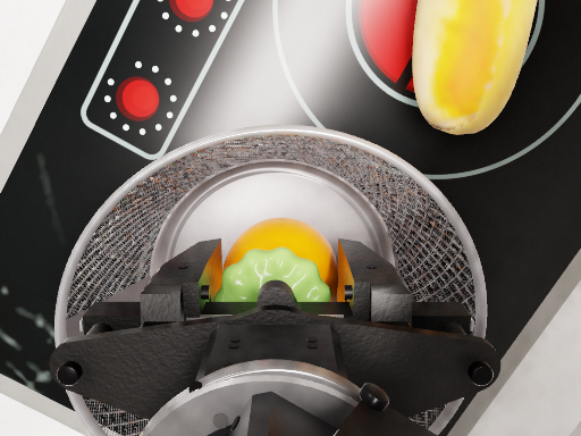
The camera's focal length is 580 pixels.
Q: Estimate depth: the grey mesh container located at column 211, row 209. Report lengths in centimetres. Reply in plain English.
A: 21.4 centimetres from the camera.
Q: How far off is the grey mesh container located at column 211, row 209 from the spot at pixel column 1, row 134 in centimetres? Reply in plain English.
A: Around 8.0 centimetres.
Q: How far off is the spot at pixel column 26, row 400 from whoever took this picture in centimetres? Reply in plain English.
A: The camera is 23.3 centimetres from the spot at pixel column 26, row 400.
